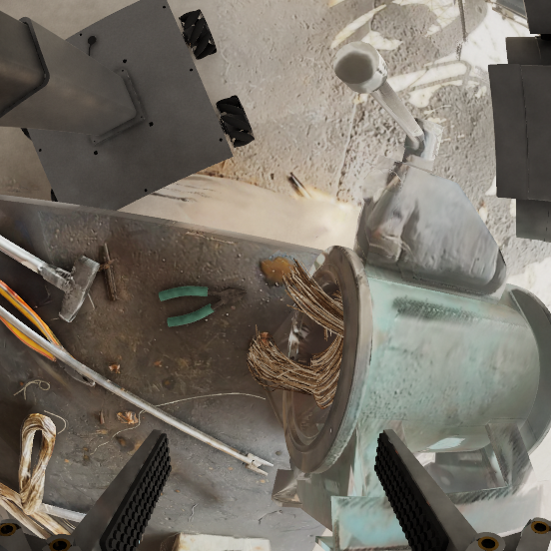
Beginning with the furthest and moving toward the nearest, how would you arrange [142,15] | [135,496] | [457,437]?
[142,15]
[457,437]
[135,496]

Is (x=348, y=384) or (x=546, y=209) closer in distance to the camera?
(x=546, y=209)

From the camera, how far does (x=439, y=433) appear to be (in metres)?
0.257

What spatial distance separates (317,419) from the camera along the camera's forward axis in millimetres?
336

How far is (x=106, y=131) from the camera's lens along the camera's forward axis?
0.940m

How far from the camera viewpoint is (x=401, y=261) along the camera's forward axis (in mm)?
292

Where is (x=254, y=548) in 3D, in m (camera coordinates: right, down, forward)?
(-0.047, 0.609, 0.671)

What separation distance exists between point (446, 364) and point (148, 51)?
1089mm

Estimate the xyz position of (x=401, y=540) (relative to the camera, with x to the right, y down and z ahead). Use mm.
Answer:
(76, 156, 171)

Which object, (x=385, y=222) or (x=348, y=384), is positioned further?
(x=385, y=222)

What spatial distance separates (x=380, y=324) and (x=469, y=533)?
0.178 metres

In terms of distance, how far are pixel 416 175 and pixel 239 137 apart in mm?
922

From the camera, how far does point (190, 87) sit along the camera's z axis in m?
0.953

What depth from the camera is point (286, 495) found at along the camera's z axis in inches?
13.38

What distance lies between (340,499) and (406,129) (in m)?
0.296

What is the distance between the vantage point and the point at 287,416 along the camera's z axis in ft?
1.123

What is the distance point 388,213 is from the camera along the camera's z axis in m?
0.303
